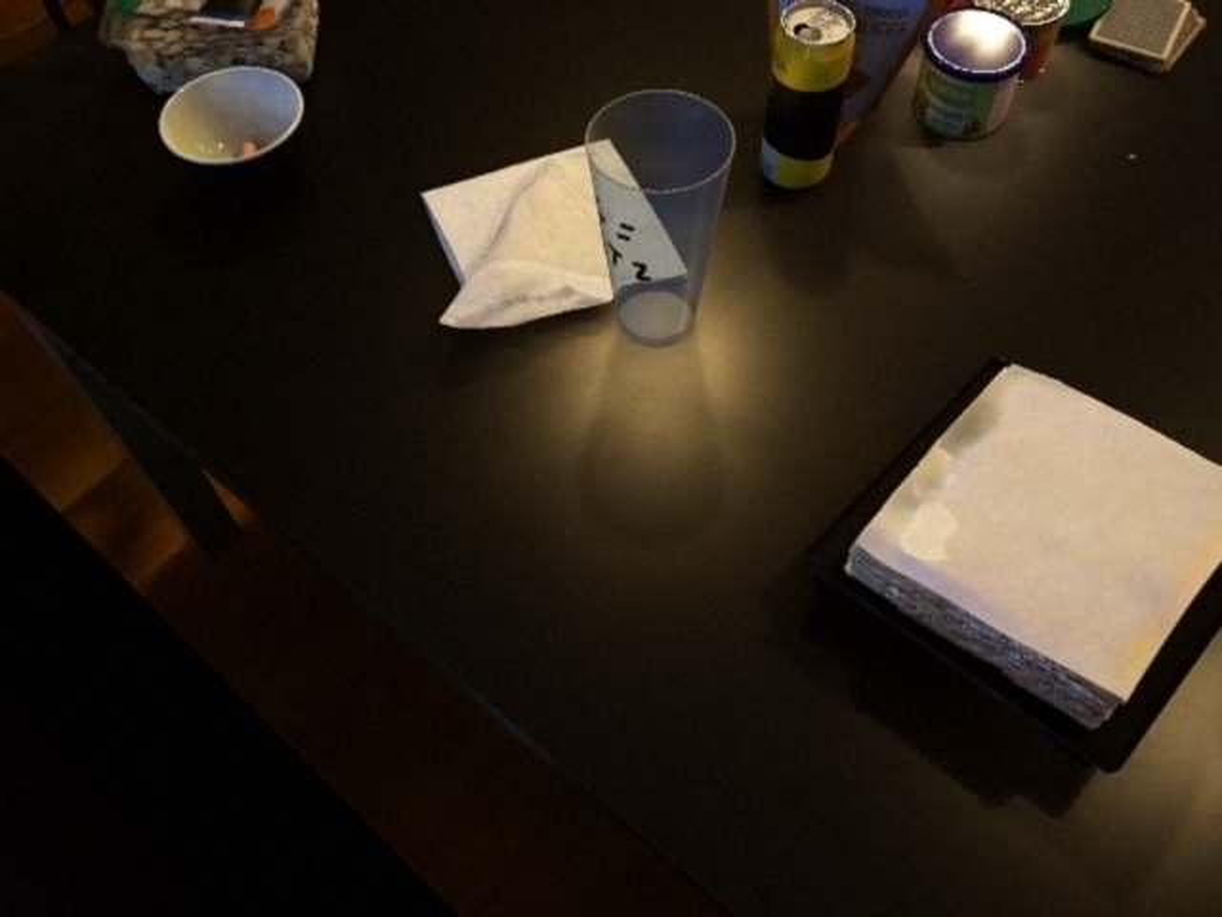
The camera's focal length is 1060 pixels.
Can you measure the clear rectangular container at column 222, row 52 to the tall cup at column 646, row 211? 48.5 centimeters
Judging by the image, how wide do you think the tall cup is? 8.0 centimeters
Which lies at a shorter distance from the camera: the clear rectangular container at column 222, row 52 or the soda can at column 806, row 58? the soda can
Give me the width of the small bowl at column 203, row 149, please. 11.3 centimeters
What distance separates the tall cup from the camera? 65.1 centimeters
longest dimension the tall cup 16.5 centimeters
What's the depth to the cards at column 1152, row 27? 95.3 centimeters
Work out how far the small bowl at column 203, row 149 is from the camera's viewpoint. 88.3 centimeters
